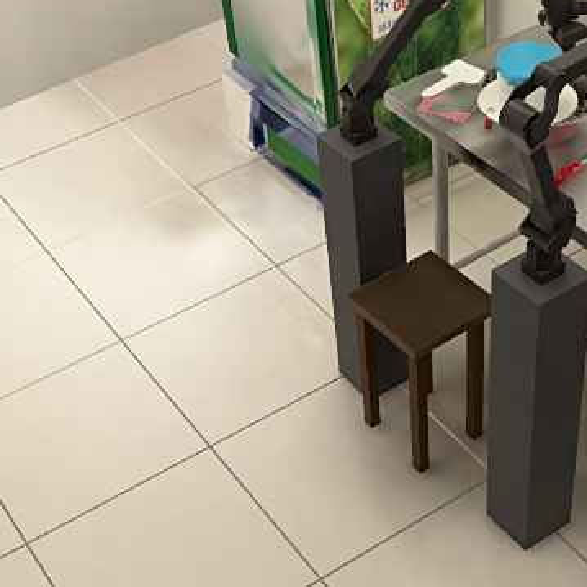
I'd like the distance from the camera to the spot at pixel (427, 296).
Answer: 9.3 feet.
Estimate depth: the spot at pixel (391, 277).
Answer: 9.5 feet.
Given 6 feet, is the wooden stool at (422, 306) nearer the camera than that? Yes or no?
Answer: No.
How much deeper does the spot at pixel (355, 306) sit in the image than the spot at pixel (550, 183)?
Answer: 2.1 feet.
How far is the spot at pixel (362, 553) away from the wooden stool at (422, 306)?
Answer: 2.0 feet.
Work out how far the spot at pixel (496, 522) is from the camera's viewpoint.
Answer: 9.4 feet.
From the spot at pixel (504, 403), how far is the spot at pixel (550, 183)?
Answer: 1.9 feet.
For this image, determine the depth of the spot at pixel (504, 403).
Answer: 8.4 feet.
